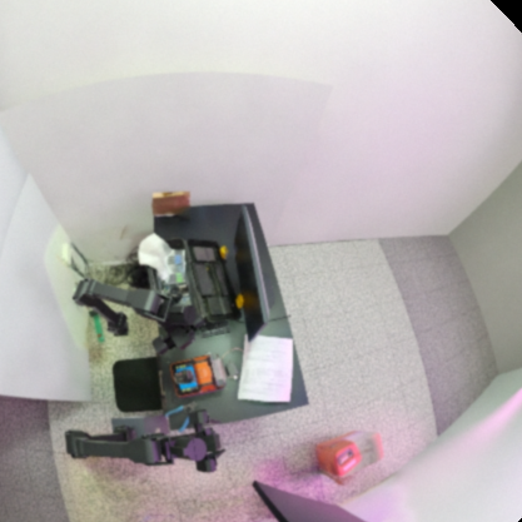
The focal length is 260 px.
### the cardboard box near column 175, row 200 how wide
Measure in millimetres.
200 millimetres

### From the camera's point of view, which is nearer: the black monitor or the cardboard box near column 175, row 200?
the black monitor

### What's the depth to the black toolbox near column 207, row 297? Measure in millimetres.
1104 millimetres

